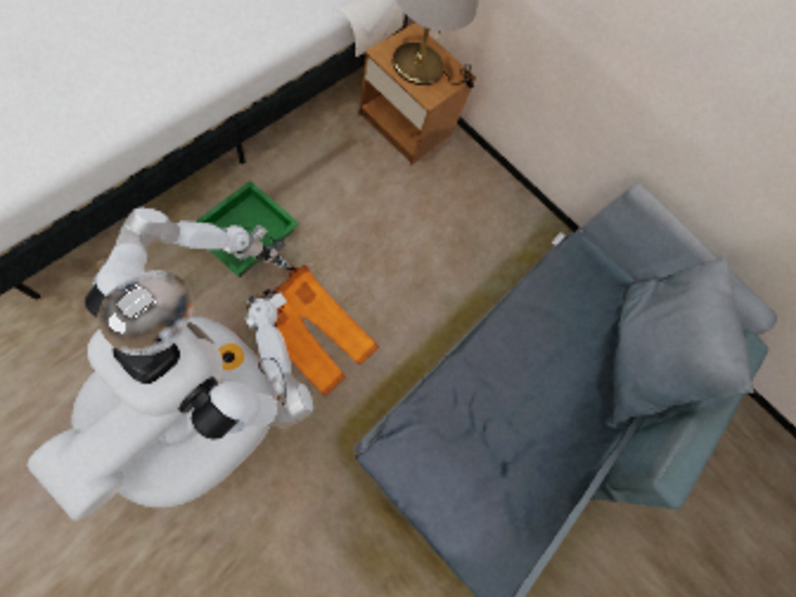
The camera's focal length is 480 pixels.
> narrower than 20 centimetres, the sofa cushion?
no
> Find the depth of the sofa cushion. No need to be exact. Write numbers in words.
one hundred seventy-nine centimetres
